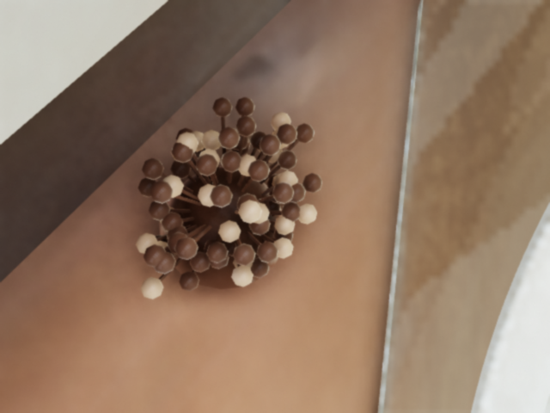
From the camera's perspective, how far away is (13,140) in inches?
6.50

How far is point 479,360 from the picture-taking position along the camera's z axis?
146 mm

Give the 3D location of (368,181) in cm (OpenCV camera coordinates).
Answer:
(4.2, -1.1, 25.5)

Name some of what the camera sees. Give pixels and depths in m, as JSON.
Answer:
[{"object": "bead ornament", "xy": [235, 249], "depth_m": 0.184}]

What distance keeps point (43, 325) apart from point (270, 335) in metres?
0.09

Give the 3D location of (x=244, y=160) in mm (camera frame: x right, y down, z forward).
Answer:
(-10, -15, 191)

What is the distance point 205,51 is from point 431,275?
13.1 cm

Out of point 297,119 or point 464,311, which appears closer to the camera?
point 464,311

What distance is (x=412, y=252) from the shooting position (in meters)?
0.22

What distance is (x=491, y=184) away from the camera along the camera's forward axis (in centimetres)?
16.3

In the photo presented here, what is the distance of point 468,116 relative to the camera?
19.3 centimetres

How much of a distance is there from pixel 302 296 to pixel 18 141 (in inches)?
4.75

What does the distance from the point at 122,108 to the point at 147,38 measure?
0.03m

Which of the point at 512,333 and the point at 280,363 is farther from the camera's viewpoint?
the point at 280,363

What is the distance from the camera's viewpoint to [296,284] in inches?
9.11

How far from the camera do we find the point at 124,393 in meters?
0.21

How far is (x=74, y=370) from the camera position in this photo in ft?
0.68

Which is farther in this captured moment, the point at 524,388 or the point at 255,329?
the point at 255,329
